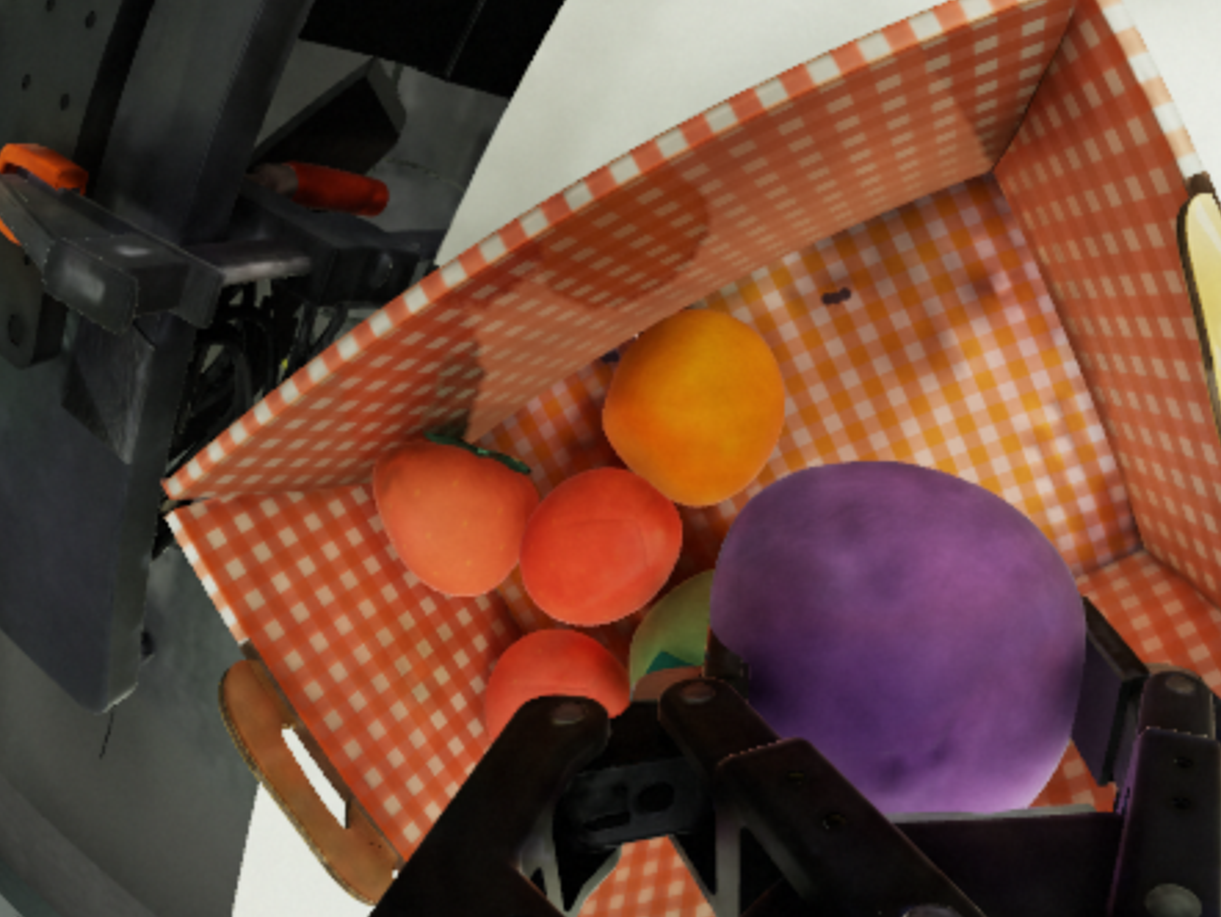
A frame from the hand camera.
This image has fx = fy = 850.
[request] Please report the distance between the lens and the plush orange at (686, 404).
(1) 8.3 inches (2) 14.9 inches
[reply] (1)
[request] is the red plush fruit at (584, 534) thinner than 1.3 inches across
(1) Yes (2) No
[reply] (2)
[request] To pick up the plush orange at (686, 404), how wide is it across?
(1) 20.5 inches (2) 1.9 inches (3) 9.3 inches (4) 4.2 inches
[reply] (2)
